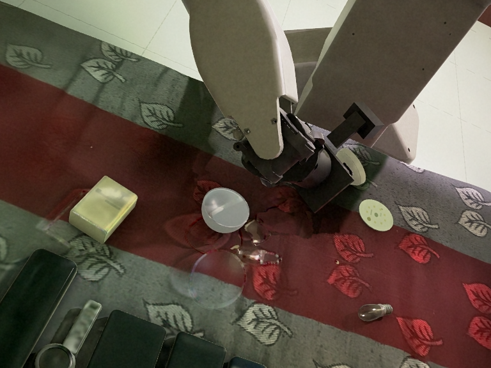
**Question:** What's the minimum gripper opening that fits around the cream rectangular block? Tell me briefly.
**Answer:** Maybe 70 millimeters.

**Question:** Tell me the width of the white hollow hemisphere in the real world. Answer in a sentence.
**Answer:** That'd be about 60 millimeters.

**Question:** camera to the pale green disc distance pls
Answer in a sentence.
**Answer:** The camera is 805 millimeters from the pale green disc.

